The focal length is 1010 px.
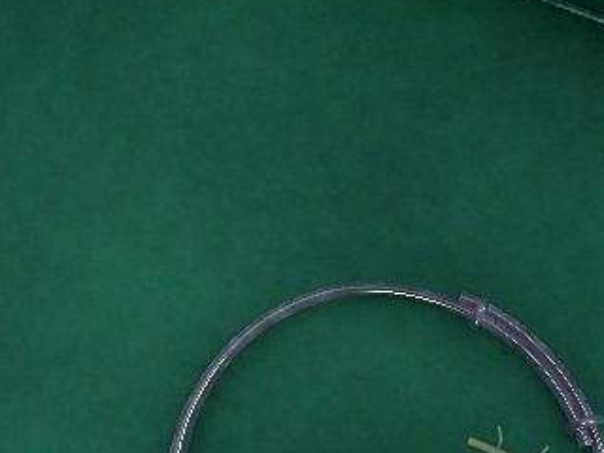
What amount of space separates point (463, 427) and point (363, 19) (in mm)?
74

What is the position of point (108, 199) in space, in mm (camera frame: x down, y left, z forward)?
(-4, 32, 174)

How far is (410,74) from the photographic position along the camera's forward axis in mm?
177

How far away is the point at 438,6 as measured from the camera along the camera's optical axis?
0.592 ft

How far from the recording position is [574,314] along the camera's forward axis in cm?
16.2

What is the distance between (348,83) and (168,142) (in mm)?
32

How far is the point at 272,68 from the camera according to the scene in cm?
17.9

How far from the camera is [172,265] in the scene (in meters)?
0.169

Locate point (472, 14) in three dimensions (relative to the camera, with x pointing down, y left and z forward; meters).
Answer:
(-0.037, -0.030, 0.180)

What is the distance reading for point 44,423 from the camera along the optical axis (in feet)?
0.533

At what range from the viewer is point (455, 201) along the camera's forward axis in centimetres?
16.9

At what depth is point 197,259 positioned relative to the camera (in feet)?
0.556
